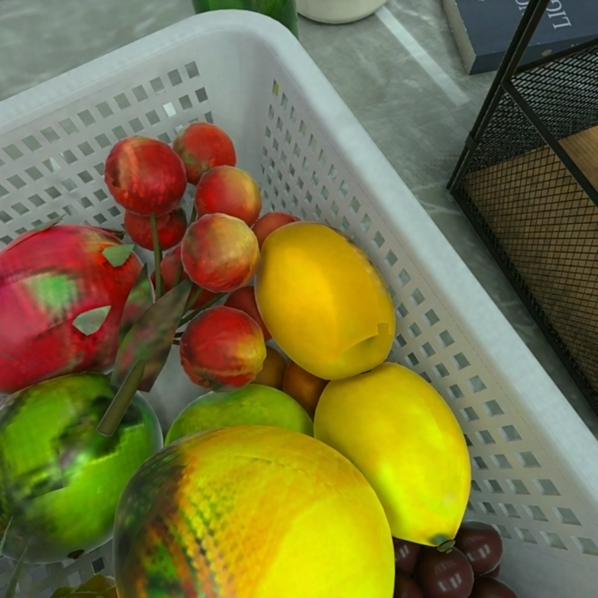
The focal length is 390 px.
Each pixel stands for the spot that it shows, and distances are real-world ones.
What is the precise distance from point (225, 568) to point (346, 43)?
1.232ft

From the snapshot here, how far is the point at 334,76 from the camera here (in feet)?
1.063

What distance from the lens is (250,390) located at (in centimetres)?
19.1

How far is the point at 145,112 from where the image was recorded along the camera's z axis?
0.735ft

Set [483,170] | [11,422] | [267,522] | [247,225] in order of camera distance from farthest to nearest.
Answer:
1. [483,170]
2. [247,225]
3. [11,422]
4. [267,522]

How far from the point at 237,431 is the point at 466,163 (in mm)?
215

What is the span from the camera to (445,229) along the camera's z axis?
0.274m

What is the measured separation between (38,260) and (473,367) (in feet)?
0.668

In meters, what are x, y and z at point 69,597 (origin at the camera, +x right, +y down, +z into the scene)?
(-0.077, 0.101, 0.132)

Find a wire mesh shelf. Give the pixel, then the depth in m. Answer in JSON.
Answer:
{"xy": [555, 200], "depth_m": 0.258}

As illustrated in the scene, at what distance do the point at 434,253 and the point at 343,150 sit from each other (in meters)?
0.063

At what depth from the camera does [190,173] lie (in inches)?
8.81

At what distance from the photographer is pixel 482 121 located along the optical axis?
21.6cm

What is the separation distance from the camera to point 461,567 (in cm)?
14.1

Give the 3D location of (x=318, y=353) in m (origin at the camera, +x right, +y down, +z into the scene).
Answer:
(0.008, 0.023, 0.168)

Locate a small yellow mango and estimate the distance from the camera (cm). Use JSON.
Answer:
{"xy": [343, 323], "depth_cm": 16.4}

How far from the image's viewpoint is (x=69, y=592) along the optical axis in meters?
0.142

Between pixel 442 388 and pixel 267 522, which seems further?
pixel 442 388

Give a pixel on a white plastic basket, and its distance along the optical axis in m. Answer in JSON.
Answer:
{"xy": [218, 45], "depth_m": 0.213}

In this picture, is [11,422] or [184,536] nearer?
[184,536]
